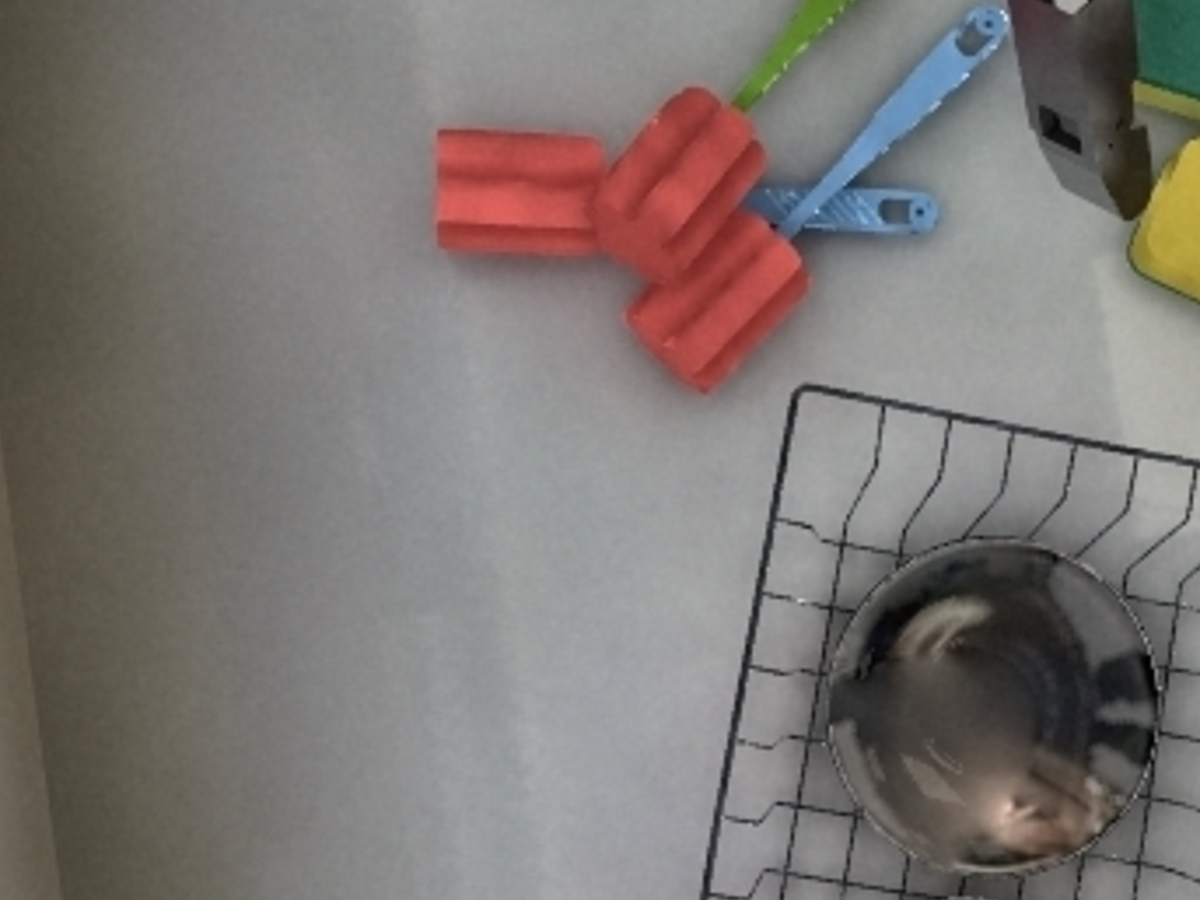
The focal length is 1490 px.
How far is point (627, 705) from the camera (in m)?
0.697
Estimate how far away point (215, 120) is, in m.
0.694
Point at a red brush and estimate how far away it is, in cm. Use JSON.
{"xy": [669, 225], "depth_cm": 64.1}
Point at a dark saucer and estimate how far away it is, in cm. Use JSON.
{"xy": [970, 646], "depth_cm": 70.3}
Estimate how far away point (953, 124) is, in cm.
73.1
